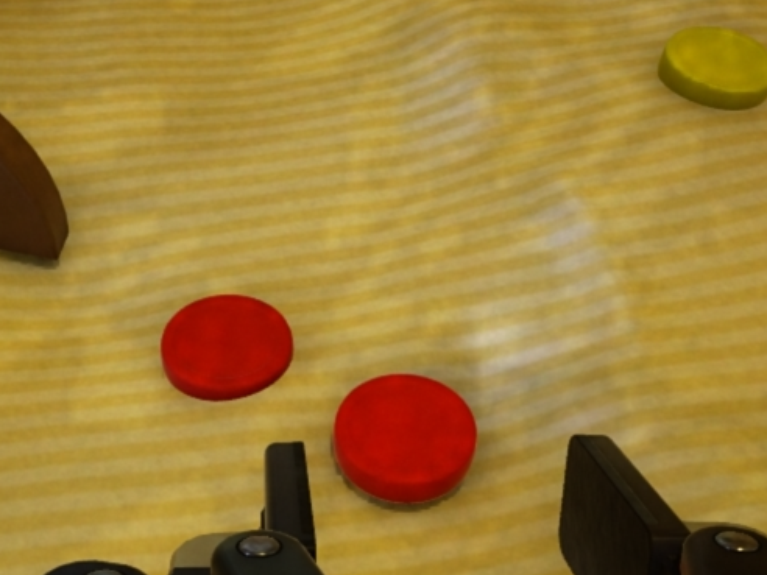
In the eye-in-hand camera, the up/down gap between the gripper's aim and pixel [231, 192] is 2.9 cm up.
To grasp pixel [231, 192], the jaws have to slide left.
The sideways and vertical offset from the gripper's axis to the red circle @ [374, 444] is 0.4 cm to the left and 1.4 cm down.
